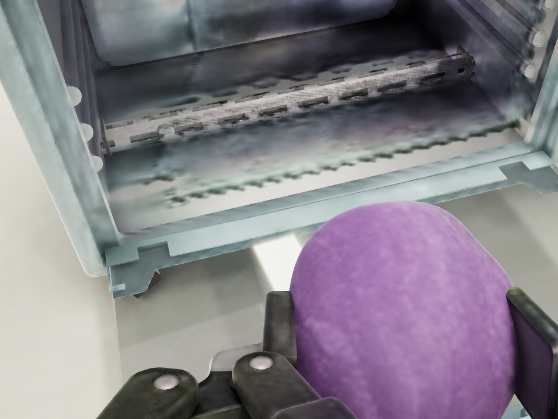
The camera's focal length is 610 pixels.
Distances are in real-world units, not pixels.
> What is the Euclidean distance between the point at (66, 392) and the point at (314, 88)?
~8.7 inches
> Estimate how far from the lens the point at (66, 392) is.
~11.8 inches
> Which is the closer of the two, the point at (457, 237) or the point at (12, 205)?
the point at (457, 237)
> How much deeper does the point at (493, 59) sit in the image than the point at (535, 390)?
~9.0 inches
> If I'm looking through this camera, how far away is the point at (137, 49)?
~16.1 inches
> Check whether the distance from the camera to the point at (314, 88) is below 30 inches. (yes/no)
yes
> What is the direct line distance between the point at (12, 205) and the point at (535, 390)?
~13.5 inches
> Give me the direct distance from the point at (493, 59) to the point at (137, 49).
~9.1 inches
